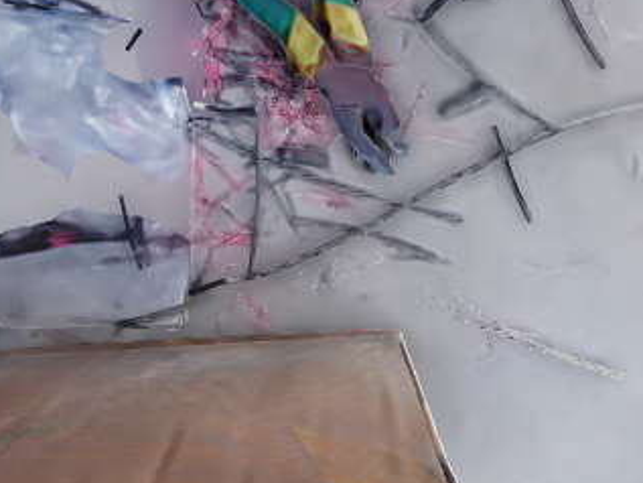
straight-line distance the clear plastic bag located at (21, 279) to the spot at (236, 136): 139 millimeters.
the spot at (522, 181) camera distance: 256 millimeters.
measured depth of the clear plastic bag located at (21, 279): 232 millimeters.
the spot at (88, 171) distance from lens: 231 millimeters.
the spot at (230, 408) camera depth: 175 millimeters.
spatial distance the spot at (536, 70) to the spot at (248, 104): 153 millimeters.
